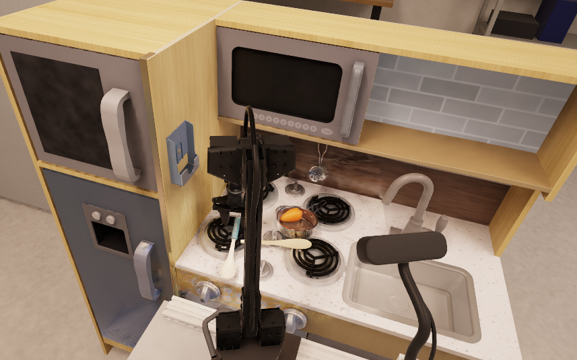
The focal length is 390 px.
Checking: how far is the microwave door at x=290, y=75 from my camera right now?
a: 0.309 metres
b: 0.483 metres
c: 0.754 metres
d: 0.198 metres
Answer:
c: 0.754 metres
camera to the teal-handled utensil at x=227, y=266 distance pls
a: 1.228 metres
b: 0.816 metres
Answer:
b: 0.816 metres
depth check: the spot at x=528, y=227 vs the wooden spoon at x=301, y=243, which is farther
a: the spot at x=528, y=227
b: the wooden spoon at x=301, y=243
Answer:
a: the spot at x=528, y=227
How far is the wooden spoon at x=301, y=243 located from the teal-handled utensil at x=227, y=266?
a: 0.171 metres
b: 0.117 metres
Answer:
a: 0.171 metres
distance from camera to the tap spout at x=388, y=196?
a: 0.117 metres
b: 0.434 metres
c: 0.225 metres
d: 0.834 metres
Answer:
d: 0.834 metres
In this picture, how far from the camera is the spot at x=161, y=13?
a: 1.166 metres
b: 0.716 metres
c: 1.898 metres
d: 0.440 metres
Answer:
b: 0.716 metres
